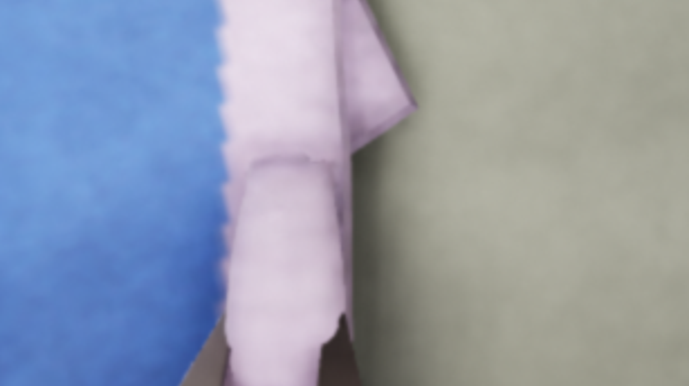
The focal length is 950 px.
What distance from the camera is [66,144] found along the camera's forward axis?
0.393ft

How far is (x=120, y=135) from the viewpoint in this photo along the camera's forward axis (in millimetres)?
120

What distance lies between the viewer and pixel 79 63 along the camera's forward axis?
120mm

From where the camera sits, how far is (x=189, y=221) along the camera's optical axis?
0.120 m

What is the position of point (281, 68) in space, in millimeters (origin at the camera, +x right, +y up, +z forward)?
(-8, 16, 121)

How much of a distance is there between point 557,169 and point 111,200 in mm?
59

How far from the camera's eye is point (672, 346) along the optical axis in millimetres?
124

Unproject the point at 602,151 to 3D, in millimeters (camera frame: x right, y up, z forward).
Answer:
(35, 6, 128)

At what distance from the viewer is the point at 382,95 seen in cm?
12.6

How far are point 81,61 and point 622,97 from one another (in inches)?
2.83

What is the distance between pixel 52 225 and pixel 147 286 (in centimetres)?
1.4

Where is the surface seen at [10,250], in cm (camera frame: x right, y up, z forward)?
(-4.1, -0.7, 12.0)

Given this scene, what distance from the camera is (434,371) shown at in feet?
0.416

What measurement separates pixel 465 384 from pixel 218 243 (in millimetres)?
38

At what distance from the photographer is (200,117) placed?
12.0cm

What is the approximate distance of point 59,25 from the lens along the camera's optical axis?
0.394 feet

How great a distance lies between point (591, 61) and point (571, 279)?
0.099 feet
